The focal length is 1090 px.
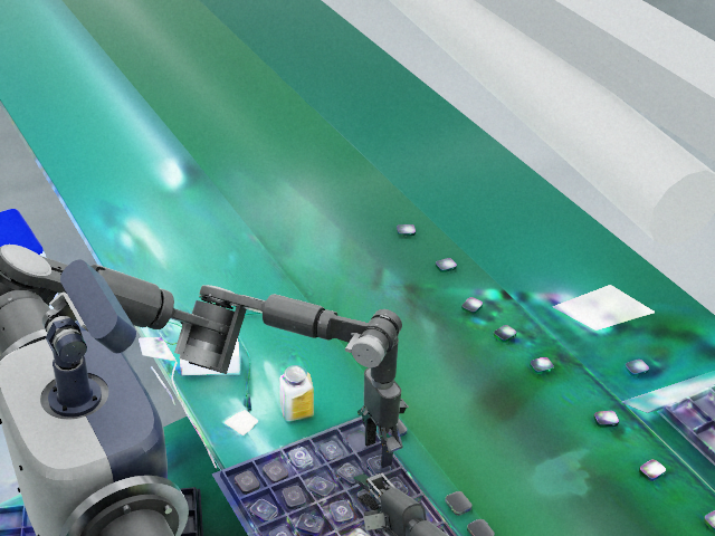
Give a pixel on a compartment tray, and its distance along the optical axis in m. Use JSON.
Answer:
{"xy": [356, 451], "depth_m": 2.176}

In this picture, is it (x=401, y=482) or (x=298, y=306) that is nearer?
(x=298, y=306)

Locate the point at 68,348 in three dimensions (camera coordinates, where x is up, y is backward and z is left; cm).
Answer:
(-10.4, -139.1, 37.0)

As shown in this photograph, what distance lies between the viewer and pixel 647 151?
28.95 inches

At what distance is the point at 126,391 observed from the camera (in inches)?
59.10

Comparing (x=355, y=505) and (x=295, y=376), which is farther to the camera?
(x=295, y=376)

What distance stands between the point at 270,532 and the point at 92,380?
0.639 m

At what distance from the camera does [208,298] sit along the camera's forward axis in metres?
2.001

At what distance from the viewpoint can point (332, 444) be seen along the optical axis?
2.194 metres

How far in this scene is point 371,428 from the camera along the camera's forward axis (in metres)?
2.145

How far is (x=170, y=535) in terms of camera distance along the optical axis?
1.404 meters

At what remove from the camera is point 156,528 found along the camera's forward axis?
1.396 meters

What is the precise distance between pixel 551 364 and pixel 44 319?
130.1cm

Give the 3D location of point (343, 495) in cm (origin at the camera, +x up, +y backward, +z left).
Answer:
(-43.9, -209.8, 2.7)

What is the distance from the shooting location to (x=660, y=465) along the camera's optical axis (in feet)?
7.182

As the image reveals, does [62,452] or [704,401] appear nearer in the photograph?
[62,452]

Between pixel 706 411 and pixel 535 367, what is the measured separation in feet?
1.219

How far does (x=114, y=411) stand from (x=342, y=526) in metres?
0.714

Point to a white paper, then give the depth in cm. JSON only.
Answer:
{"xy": [150, 348], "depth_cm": 240.8}
